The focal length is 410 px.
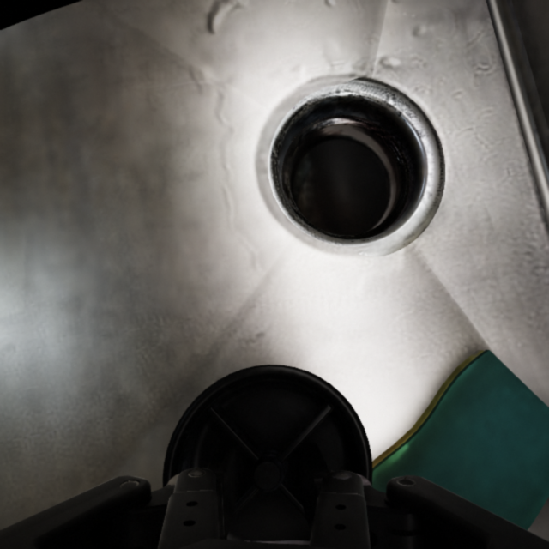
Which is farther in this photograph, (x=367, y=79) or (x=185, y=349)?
(x=367, y=79)

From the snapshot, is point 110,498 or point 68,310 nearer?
point 110,498

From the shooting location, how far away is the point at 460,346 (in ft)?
0.761

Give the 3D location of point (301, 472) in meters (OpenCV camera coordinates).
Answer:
(0.011, 0.078, 0.161)

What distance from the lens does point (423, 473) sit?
0.211 m

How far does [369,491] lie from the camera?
12.7 centimetres

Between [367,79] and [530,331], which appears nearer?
[530,331]

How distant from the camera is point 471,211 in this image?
9.49 inches

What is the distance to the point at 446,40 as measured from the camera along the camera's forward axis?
0.828ft

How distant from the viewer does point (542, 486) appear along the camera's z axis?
0.209 m

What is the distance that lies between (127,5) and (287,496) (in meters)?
0.284

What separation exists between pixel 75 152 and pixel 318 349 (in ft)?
0.596

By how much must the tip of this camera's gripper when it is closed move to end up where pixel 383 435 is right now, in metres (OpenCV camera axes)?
(0.062, 0.009, 0.057)

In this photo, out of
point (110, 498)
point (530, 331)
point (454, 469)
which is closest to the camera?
point (110, 498)

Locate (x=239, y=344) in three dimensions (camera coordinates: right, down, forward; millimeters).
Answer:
(-20, 39, 231)

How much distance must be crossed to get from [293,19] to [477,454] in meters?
0.272

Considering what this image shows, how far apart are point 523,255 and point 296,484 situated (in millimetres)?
178

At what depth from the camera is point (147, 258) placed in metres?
0.235

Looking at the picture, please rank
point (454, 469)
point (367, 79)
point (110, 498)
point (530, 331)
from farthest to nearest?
1. point (367, 79)
2. point (530, 331)
3. point (454, 469)
4. point (110, 498)

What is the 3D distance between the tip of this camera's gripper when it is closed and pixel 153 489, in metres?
0.089

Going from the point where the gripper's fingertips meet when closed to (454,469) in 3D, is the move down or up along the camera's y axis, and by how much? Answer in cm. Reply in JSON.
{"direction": "down", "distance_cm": 2.1}

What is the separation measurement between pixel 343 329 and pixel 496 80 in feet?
0.578

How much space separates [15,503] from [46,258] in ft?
0.429

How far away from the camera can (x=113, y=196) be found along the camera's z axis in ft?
0.782

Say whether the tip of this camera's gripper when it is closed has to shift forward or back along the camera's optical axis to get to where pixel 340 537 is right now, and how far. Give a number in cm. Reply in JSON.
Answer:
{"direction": "back", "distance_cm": 8.5}

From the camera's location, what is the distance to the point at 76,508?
105 millimetres

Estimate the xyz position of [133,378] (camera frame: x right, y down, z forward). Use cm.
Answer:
(-7.8, 5.8, 22.7)
